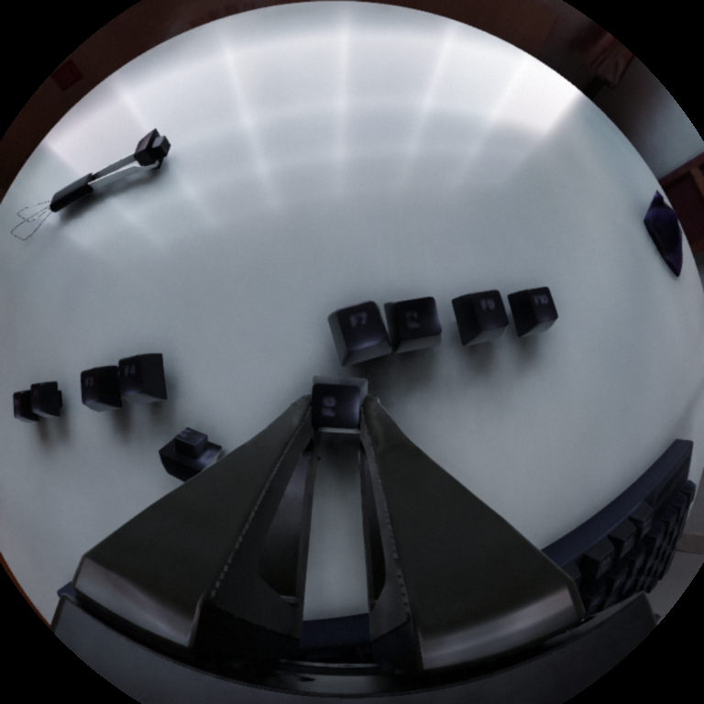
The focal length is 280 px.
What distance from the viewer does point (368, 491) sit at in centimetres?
7.1

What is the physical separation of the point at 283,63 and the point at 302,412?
0.217m

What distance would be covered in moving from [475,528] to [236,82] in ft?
0.759

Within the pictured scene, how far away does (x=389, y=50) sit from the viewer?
4.81 inches

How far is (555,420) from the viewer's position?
100 mm

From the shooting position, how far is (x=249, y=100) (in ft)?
0.359

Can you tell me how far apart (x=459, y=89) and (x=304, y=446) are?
221mm

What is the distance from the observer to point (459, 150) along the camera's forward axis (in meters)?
0.111

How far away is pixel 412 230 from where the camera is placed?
104mm

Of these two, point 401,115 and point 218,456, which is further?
point 401,115

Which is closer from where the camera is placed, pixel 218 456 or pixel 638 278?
pixel 218 456

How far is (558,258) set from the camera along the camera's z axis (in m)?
0.108

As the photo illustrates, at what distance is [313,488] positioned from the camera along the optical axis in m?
0.076

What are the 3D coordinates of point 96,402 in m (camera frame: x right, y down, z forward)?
(-0.096, 0.019, 0.074)

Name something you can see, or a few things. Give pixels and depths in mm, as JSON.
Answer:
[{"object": "keycap puller", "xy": [83, 187], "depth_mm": 89}]

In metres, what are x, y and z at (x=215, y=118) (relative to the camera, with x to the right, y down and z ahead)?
(-0.076, -0.131, 0.107)

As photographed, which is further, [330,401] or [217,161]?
[217,161]

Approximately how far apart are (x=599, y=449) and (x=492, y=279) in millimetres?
107
